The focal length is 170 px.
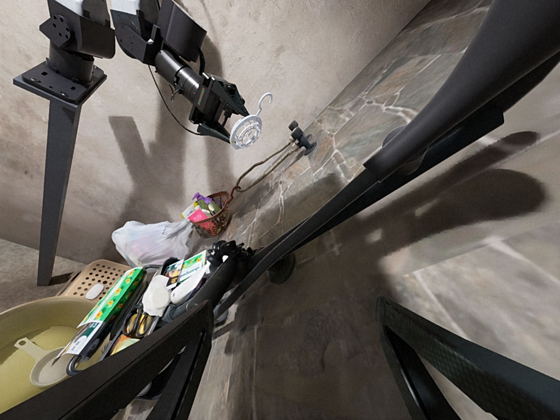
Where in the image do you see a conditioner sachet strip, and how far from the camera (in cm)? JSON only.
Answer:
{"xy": [84, 335], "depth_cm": 36.7}

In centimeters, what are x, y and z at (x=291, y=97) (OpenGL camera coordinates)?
(4.1, 39.2, -58.9)

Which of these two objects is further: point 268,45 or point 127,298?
point 268,45

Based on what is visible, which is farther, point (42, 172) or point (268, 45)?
point (42, 172)

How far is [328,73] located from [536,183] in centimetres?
59.3

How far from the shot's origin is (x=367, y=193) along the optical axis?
0.18 meters

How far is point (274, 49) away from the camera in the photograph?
0.51m

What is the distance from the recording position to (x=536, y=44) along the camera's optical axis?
0.262 ft

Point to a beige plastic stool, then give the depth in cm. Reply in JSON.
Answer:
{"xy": [91, 266], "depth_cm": 102.8}

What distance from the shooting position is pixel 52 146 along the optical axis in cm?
49.0

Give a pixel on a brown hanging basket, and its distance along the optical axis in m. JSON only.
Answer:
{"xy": [221, 228], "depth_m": 0.689}

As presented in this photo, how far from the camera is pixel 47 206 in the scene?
636mm

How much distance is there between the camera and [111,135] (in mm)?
661

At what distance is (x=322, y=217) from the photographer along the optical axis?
0.16 meters

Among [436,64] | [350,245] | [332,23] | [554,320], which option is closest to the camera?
[554,320]

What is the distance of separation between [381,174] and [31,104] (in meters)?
1.10

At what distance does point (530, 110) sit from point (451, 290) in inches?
7.51

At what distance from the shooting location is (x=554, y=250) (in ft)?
0.36

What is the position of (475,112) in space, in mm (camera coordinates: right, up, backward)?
(156, 78, -135)

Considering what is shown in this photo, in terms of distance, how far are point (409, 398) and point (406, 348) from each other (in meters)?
0.01

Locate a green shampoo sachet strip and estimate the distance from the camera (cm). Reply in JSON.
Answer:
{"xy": [123, 293], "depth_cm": 43.5}
